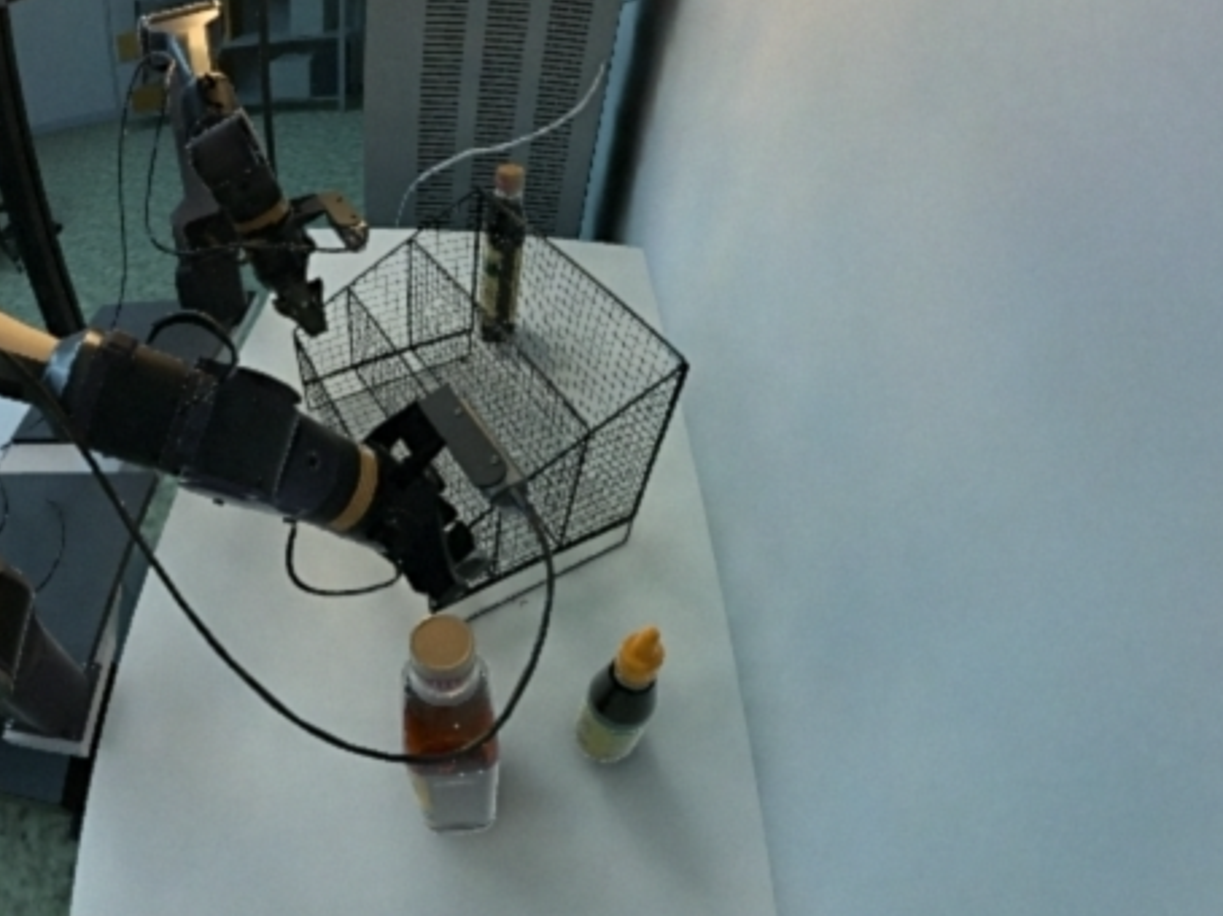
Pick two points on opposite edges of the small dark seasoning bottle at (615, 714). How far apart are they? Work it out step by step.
Physical span ≈ 5.3 cm
Edge pixels: (582, 701), (646, 726)
Span in pixels = sqrt((646 - 582)^2 + (726 - 701)^2) = 69 px
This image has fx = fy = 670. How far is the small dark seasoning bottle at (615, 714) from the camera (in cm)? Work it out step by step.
Distance from the camera = focal length * physical span / span in pixels = 670 * 5.3 / 69 = 51.5 cm
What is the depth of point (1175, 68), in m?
0.150
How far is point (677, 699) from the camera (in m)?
0.606
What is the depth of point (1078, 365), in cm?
24.1
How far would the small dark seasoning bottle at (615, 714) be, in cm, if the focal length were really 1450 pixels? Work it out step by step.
Distance from the camera = focal length * physical span / span in pixels = 1450 * 5.3 / 69 = 111.4 cm
